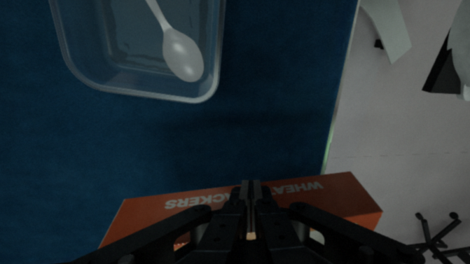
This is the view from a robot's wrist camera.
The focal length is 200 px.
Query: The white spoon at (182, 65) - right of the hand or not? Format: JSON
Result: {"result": false}
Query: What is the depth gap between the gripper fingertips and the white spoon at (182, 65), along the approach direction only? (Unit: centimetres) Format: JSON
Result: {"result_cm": 7.9}
